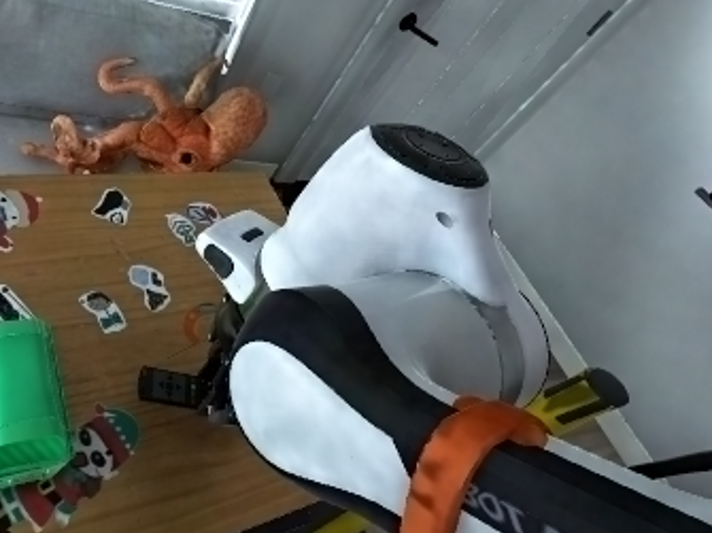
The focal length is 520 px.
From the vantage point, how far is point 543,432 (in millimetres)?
208

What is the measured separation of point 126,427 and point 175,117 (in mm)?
1055

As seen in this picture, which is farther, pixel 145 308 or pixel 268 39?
pixel 268 39

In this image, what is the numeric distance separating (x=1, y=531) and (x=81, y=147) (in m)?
1.04

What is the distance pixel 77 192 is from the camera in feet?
2.08

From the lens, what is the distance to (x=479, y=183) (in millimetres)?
309

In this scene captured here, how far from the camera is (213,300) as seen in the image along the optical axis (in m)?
0.67

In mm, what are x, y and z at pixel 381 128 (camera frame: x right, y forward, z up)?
(8, 313, 79)

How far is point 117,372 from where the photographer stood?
1.733ft

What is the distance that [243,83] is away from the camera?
1871 millimetres

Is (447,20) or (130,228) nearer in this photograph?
(130,228)

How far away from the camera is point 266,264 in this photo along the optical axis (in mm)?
363

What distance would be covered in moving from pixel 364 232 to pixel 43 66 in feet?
4.46

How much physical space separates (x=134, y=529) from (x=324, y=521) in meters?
1.17

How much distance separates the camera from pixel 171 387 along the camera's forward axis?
0.50 meters

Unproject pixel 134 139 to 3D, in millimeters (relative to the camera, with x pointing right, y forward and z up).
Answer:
(-610, 1309, 355)

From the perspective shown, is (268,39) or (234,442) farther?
(268,39)

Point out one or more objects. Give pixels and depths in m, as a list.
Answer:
- black remote control (149, 379): 0.492 m
